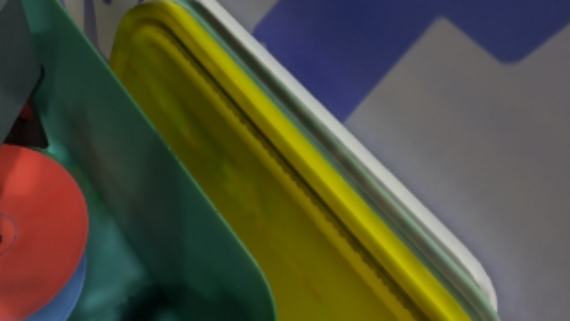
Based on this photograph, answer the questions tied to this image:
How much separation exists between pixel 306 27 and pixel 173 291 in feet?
0.806

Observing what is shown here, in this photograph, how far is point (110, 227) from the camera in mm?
348

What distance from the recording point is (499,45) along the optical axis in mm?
153

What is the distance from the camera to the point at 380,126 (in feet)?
0.684

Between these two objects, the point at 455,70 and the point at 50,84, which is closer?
the point at 455,70

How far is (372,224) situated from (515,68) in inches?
3.64

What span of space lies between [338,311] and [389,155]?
0.102 meters

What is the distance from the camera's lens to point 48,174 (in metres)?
0.322

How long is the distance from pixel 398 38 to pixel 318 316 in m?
0.176

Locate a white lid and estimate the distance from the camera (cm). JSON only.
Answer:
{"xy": [427, 220], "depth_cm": 21.3}

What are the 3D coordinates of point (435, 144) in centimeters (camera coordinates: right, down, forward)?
(7.1, -0.8, 19.3)

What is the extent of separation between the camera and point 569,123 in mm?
154

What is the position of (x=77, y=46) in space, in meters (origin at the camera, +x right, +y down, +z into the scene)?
(-0.149, -0.081, 0.234)

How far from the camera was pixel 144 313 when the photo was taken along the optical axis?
12.81 inches

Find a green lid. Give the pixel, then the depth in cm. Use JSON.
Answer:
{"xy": [375, 192], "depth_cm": 20.9}

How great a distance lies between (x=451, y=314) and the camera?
0.621 feet

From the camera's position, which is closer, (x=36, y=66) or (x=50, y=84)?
(x=36, y=66)

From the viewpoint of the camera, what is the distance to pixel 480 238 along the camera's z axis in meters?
0.206
